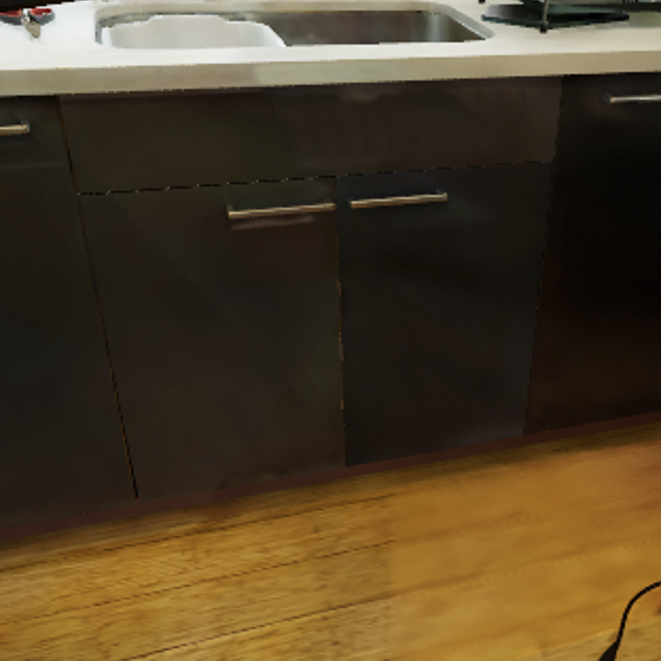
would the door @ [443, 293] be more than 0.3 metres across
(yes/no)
yes
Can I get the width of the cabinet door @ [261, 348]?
0.4 metres
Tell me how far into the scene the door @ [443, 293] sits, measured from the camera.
1.6 metres
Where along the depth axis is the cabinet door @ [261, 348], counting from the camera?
1.5 metres
